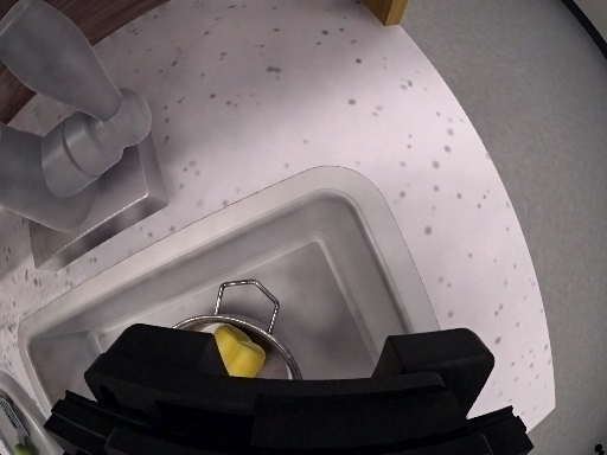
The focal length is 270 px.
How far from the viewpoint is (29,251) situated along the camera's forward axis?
0.12 metres

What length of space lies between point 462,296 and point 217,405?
120mm

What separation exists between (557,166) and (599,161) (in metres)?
0.46

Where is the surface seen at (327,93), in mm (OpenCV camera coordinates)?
(12, -67, 125)

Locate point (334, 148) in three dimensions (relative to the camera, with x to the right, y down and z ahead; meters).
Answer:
(0.014, -0.036, 0.121)

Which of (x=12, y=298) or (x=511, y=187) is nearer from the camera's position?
(x=12, y=298)

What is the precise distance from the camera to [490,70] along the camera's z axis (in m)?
0.81

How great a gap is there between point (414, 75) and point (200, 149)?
0.12 meters

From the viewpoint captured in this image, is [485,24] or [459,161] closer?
[459,161]

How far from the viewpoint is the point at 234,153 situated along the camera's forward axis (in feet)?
0.40

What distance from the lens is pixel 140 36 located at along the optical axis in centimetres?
13.4

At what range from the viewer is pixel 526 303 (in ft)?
0.36

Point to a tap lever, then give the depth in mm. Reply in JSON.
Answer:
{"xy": [57, 64], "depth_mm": 40}

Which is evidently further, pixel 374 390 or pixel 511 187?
pixel 511 187

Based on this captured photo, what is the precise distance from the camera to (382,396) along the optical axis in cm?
3.3

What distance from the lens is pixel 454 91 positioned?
0.79 meters

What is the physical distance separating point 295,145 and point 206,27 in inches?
4.14

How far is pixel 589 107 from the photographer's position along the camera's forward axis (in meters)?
0.81
